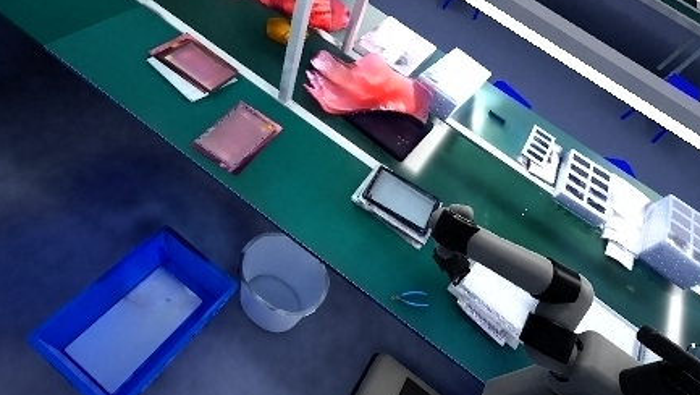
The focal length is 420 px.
Distance from camera: which is greater, the spot at pixel x=78, y=305 or the white bucket seen at x=269, y=269?
The white bucket seen at x=269, y=269
If I'm looking through this camera, how far away is the crumpled red bag seen at x=348, y=91 in metres?
1.67 m
Depth of the white crumpled cloth seen at x=631, y=211 from the viewer in metres?
1.83 m
Guess how far the blue crate seen at x=104, y=298 is from the lens. Use metres.
1.70 m
When you look at this photo, can you tell me which of the two, the spot at pixel x=309, y=169 or the spot at pixel x=526, y=161, is positioned farther away from the camera that took it?
The spot at pixel x=526, y=161
does the spot at pixel x=33, y=389 sit further than 1 m away from the lens
(Y/N)
Y
Check whether the distance from the camera to the spot at pixel x=134, y=287 is below 0.9 m. (Y/N)
N
depth from camera for the spot at pixel x=468, y=308
Use metres.
1.35 m
